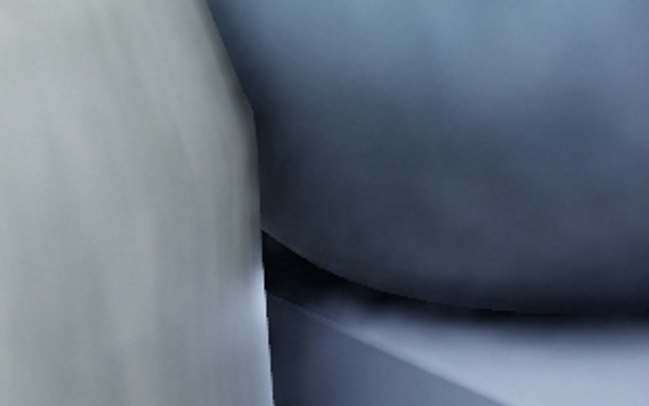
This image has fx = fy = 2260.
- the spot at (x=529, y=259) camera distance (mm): 539
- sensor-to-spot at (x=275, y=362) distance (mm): 603
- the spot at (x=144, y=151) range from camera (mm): 466
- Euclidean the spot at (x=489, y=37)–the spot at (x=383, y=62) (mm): 26
